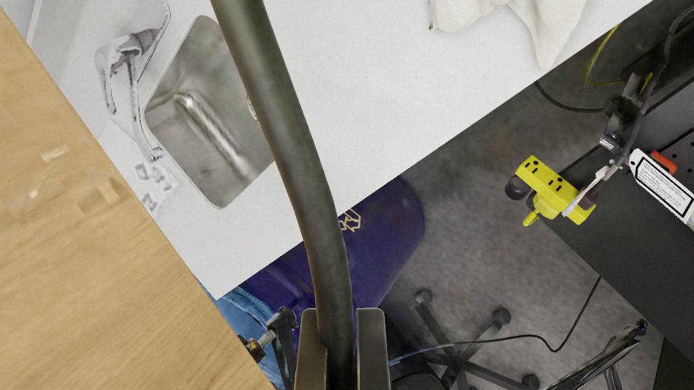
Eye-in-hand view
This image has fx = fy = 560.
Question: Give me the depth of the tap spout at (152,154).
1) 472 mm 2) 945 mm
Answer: 2

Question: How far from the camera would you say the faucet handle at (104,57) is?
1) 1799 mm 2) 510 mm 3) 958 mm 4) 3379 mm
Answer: 3

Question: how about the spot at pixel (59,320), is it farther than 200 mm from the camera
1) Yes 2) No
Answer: 1

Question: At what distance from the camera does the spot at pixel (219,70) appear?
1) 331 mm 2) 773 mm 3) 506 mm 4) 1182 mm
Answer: 4

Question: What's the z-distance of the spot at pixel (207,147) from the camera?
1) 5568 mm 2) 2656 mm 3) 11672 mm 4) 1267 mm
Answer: 4

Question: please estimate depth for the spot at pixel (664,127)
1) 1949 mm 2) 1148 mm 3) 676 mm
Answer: 3

